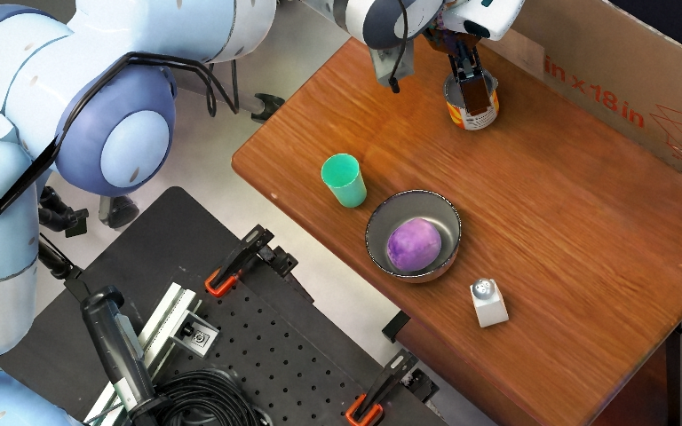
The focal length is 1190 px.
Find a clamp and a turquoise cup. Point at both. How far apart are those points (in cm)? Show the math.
Clamp: pixel (241, 257), depth ~ 152.2 cm
Turquoise cup: pixel (338, 171), depth ~ 153.0 cm
Gap in the image plane ~ 16.7 cm
Depth gap = 153.0 - 152.2 = 0.8 cm
Distance = sqrt(gap in the image plane**2 + depth gap**2) = sqrt(16.7**2 + 0.8**2) = 16.7 cm
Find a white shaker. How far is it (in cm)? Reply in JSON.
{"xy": [497, 312], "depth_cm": 139.6}
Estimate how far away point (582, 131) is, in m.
1.508
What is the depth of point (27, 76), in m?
0.950
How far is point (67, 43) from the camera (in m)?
0.967
